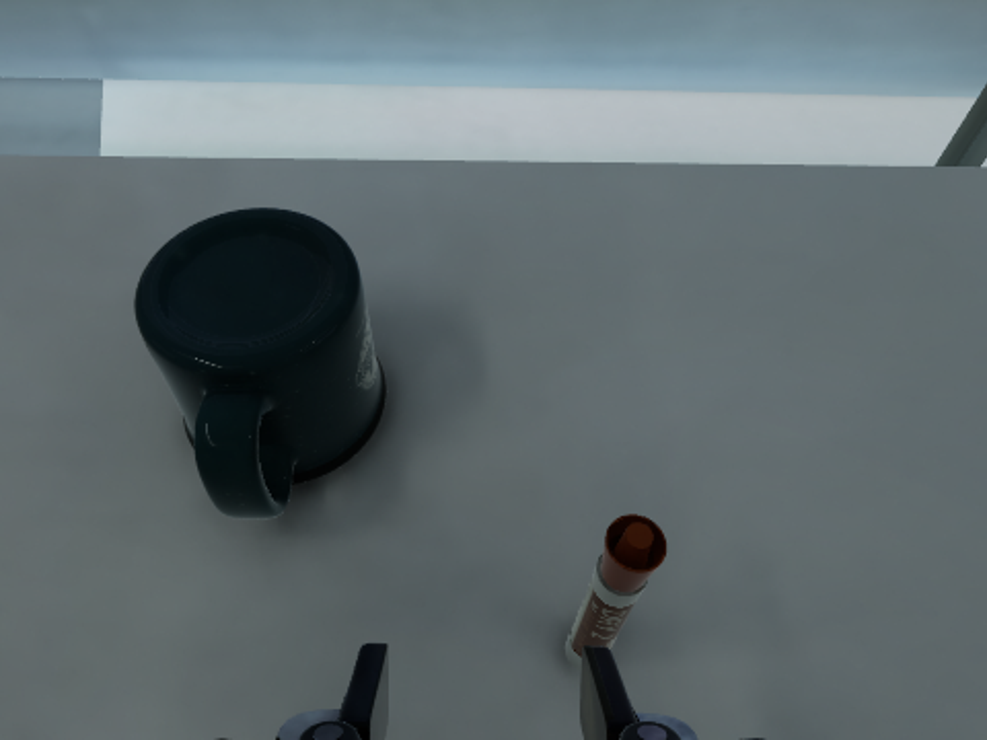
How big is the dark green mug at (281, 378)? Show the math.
Physical size ≈ 13.1 cm
Edges: (215, 215), (322, 476)
Size in the image = sqrt((322 - 215)^2 + (476 - 215)^2) = 282 px
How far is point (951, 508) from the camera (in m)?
0.366
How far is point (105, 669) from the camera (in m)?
0.318
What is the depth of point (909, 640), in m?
0.329
